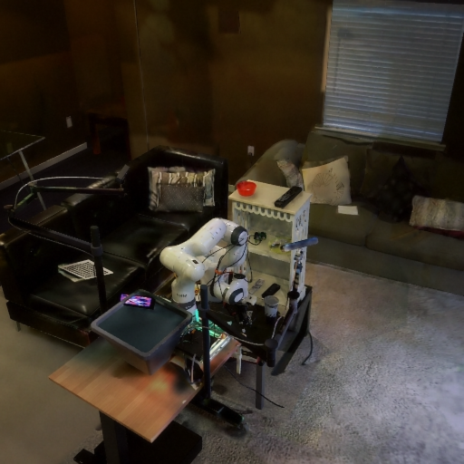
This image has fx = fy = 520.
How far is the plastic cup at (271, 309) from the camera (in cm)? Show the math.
Actual span ~ 17.4 cm
Edge pixels: (271, 295), (271, 324)
Apparent span = 324 - 295 = 29 px
Distance = focal length * actual span / apparent span = 520 * 17.4 / 29 = 312.0 cm
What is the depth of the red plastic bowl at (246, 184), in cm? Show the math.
Actual span ~ 10.5 cm
Edge pixels: (237, 188), (255, 188)
Apparent span = 255 - 237 = 18 px
Distance = focal length * actual span / apparent span = 520 * 10.5 / 18 = 303.3 cm
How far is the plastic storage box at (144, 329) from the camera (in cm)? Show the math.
Actual span ~ 34.0 cm
Edge pixels: (110, 308), (174, 347)
Apparent span = sqrt((174 - 110)**2 + (347 - 308)**2) = 75 px
Distance = focal length * actual span / apparent span = 520 * 34.0 / 75 = 235.7 cm
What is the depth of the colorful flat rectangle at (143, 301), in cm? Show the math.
Actual span ~ 13.0 cm
Edge pixels: (127, 300), (154, 303)
Apparent span = sqrt((154 - 127)**2 + (303 - 300)**2) = 27 px
Distance = focal length * actual span / apparent span = 520 * 13.0 / 27 = 250.4 cm
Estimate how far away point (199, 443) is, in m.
2.717
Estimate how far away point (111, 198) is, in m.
4.078
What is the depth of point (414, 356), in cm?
342.4
